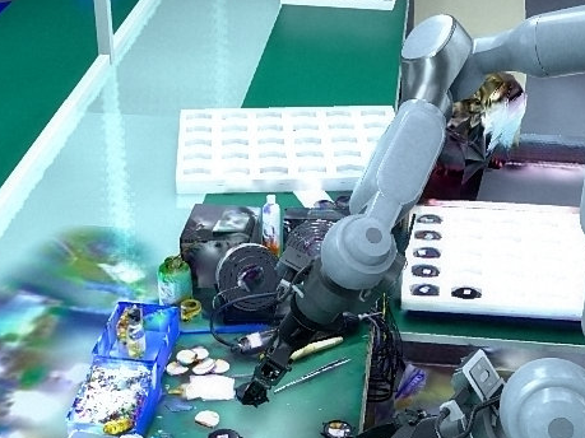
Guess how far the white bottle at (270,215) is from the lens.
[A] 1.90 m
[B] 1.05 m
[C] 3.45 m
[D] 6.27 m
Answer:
[A] 1.90 m
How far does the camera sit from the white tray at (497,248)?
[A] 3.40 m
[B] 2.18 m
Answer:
[B] 2.18 m
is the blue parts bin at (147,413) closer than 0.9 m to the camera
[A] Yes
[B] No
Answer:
[B] No
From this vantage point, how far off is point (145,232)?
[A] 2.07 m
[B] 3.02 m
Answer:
[A] 2.07 m
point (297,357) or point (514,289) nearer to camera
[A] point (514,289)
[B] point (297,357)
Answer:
[B] point (297,357)
